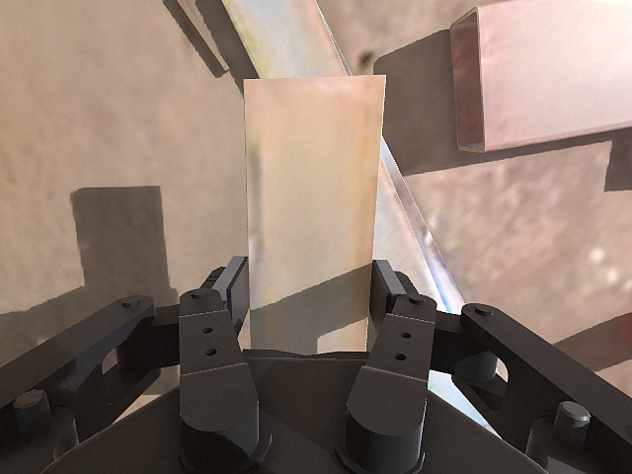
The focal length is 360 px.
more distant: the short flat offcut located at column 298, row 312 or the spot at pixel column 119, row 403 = the short flat offcut located at column 298, row 312
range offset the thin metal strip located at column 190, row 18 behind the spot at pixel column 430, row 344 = 13.7 centimetres
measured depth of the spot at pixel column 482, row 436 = 6.3 centimetres
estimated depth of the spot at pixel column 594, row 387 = 7.5 centimetres
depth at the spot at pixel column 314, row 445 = 6.0 centimetres
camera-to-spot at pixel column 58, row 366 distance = 7.7 centimetres
